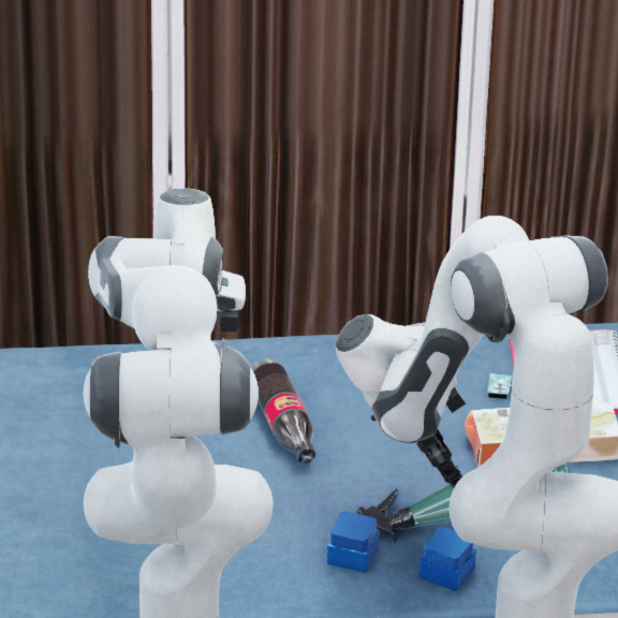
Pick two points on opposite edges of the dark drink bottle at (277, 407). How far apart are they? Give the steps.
Physical size ~ 6.3 cm
Edge pixels: (264, 414), (299, 396)
Size in pixels = sqrt((299 - 264)**2 + (414 - 396)**2) = 39 px
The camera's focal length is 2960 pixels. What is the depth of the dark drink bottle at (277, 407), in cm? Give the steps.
Depth = focal length * physical size / size in pixels = 2960 * 6.3 / 39 = 478.2 cm
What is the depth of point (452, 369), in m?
4.149
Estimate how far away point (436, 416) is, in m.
4.244
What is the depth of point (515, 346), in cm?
394.1
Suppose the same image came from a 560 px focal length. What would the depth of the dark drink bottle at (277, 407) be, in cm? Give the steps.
Depth = focal length * physical size / size in pixels = 560 * 6.3 / 39 = 90.5 cm
